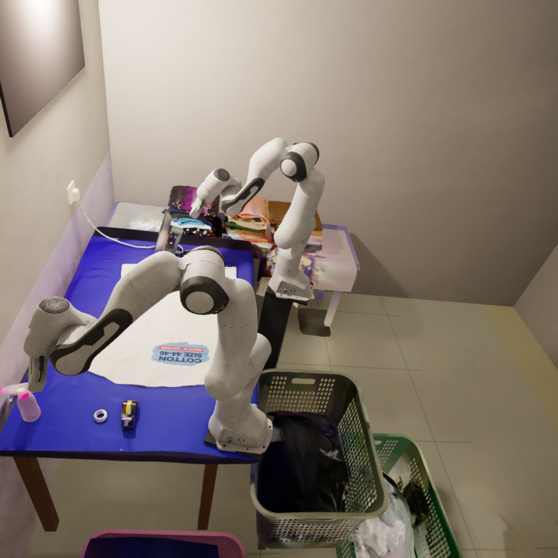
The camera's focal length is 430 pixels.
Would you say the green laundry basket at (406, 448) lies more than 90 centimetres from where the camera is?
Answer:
yes
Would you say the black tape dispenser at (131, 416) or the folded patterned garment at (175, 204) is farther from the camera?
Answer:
the folded patterned garment
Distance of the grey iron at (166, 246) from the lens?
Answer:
217 centimetres
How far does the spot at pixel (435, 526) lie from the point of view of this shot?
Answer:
189 centimetres
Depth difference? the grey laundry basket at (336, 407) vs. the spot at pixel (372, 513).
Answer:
54 centimetres
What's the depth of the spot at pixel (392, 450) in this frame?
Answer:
218 centimetres
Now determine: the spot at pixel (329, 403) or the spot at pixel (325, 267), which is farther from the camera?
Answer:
the spot at pixel (325, 267)
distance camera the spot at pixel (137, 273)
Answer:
106 centimetres
